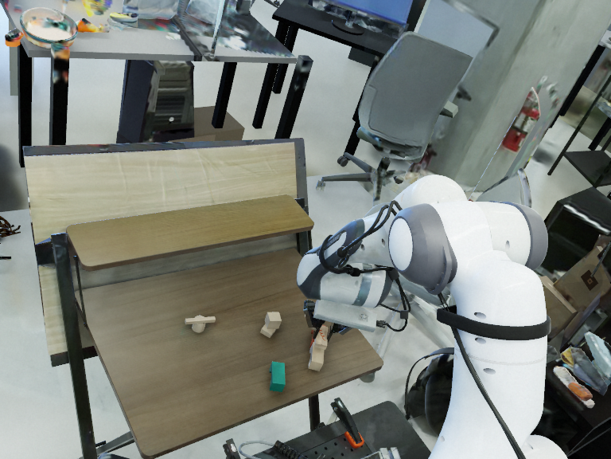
How much extra depth does the board at (x=196, y=178) have over point (x=46, y=205)? I need it in centimetres. No need to be exact. Say it as you would aloud.
Answer:
Twenty-one centimetres.
what depth is the green arch block at (x=275, y=381) at
I need it in centimetres. No need to be exact. Say it as you would aloud.
Answer:
One hundred thirty centimetres.
Point (x=90, y=205) — depth? I need it in centimetres. No need to be exact. Say it as you would aloud.
Answer:
One hundred thirty-eight centimetres.
Estimate depth: the natural arch block at (x=318, y=355). I need it in centimetres. No need to be exact. Say it as you would aloud.
Answer:
One hundred thirty-nine centimetres.
Please tell me the depth of point (x=426, y=276) as seen from the camera. I need it in centimetres. No need to be exact. Say it as you would aloud.
Answer:
Seventy-four centimetres.
